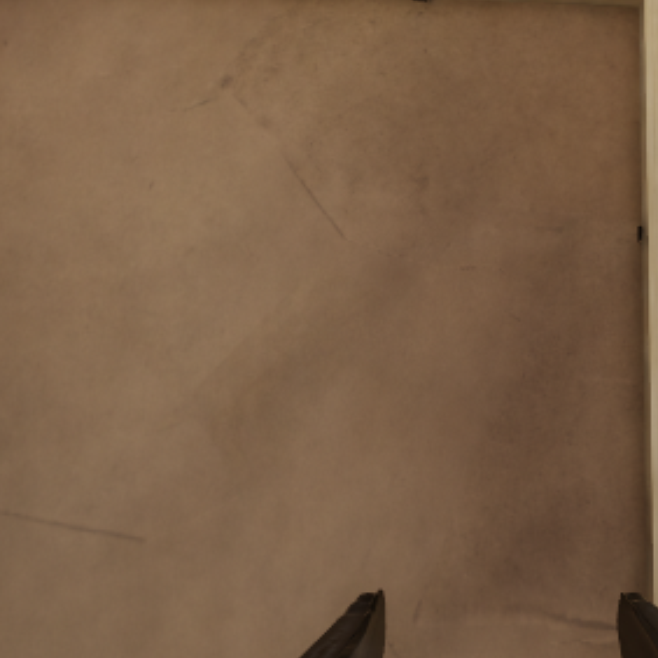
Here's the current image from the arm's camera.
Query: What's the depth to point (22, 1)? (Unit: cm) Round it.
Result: Approximately 22 centimetres
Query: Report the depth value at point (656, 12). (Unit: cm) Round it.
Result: Approximately 15 centimetres
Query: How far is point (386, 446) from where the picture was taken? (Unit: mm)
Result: Approximately 177 millimetres
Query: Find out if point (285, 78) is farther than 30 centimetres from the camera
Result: No
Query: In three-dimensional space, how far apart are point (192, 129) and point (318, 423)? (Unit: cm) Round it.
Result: Approximately 11 centimetres
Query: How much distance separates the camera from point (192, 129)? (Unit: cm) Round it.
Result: Approximately 20 centimetres
